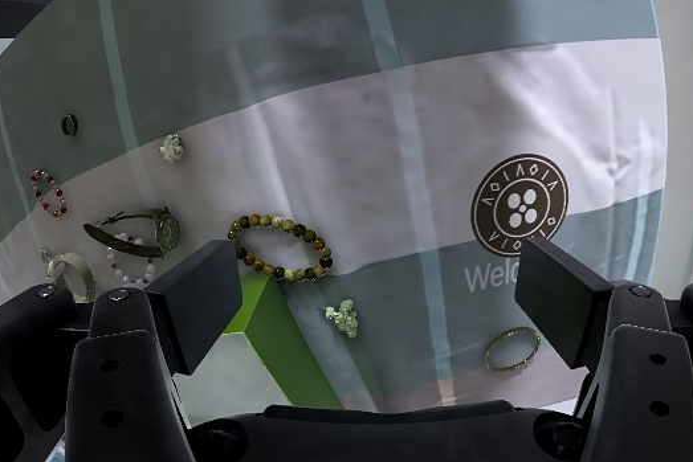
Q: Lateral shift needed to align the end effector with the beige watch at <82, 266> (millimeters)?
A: 294 mm to the left
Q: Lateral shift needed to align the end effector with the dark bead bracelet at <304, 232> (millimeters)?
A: 50 mm to the left
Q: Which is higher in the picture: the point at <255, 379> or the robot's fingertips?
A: The robot's fingertips
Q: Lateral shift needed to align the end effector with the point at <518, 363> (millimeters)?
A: 150 mm to the right
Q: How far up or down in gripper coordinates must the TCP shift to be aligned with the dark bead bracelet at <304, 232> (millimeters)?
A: 26 mm down
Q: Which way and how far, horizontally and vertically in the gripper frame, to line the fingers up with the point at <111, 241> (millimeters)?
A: 225 mm to the left / 39 mm down
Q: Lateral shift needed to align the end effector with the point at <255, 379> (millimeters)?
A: 122 mm to the left
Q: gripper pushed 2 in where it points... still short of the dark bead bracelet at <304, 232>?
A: Yes
